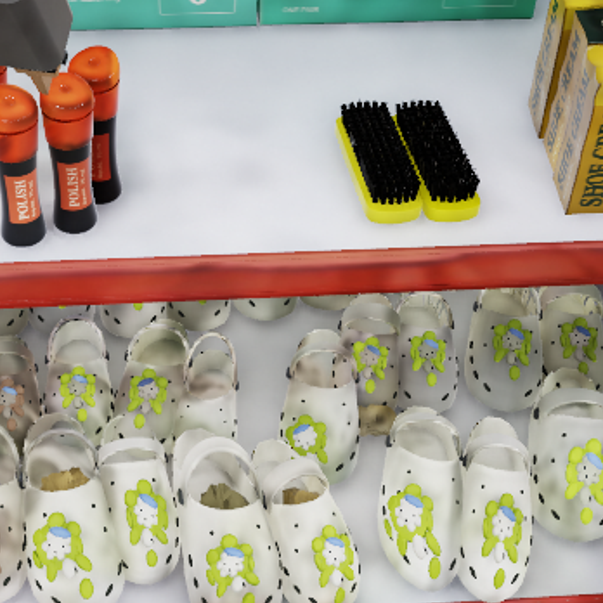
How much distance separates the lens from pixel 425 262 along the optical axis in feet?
3.274

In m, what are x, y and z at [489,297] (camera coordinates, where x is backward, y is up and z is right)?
(-1.455, 0.006, 0.227)

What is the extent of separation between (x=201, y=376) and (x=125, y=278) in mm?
381

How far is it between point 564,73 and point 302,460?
1.435 feet

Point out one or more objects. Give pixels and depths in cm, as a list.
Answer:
- white clog (227, 584): 107.6 cm

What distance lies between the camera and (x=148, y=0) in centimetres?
119.1

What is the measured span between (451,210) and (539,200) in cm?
9.4

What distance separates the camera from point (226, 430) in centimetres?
123.8

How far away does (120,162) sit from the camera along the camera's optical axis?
1.052m

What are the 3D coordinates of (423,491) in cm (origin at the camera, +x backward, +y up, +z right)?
(-117.3, -18.4, 11.8)

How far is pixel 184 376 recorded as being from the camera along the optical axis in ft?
4.164

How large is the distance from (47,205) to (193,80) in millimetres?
231

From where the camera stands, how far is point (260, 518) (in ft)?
3.643

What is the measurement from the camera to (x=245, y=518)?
1.100 metres

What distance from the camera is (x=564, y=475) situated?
120.7 cm
